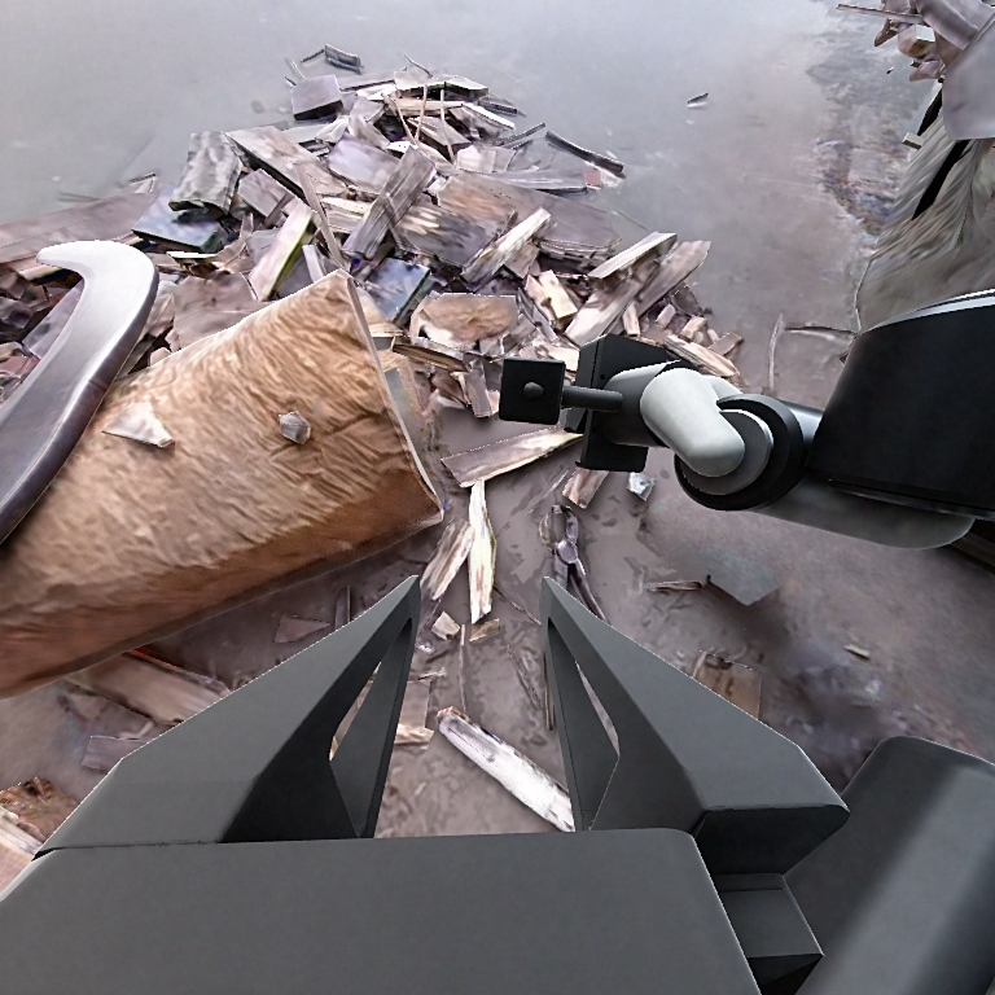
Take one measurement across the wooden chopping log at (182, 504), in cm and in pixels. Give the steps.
Actual span ≈ 17.0 cm
Edge pixels: (130, 374), (225, 611)
Apparent span = √((225 − 130)² + (611 − 374)²) = 255 px
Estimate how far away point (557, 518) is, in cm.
31.2
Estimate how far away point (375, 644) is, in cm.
6.8
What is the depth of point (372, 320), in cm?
32.5
